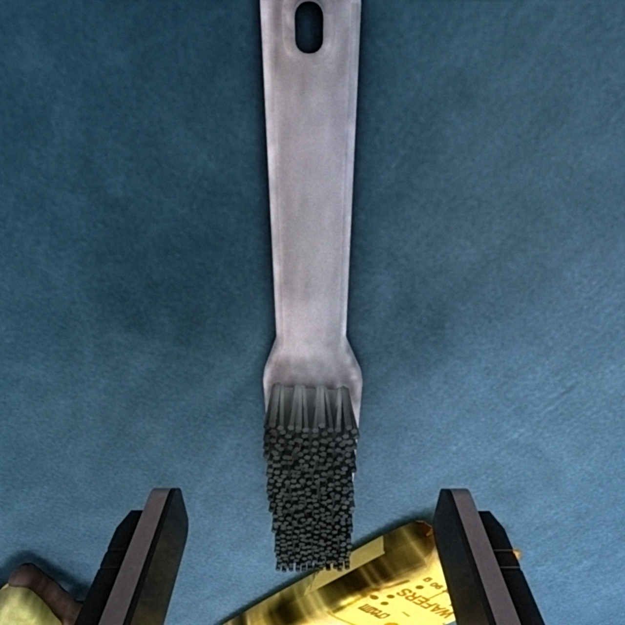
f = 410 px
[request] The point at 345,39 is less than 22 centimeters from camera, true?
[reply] Yes
